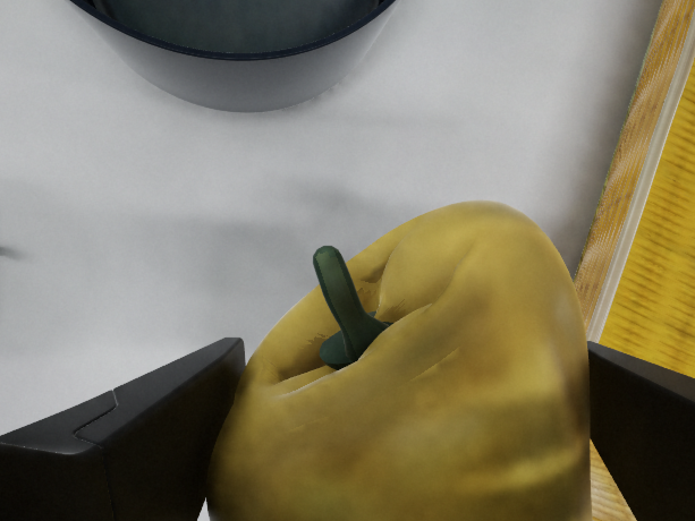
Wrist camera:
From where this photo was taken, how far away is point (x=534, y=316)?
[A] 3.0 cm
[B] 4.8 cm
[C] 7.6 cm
C
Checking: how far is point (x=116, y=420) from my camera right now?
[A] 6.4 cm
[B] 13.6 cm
A
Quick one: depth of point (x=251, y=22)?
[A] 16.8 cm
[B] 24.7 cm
B
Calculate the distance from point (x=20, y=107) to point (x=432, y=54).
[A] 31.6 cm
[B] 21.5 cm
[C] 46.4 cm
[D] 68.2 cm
B
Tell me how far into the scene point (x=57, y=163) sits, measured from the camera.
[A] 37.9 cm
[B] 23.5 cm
B
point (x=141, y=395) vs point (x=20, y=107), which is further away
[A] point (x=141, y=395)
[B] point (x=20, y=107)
B
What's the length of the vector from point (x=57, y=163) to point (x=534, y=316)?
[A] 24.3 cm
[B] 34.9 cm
A
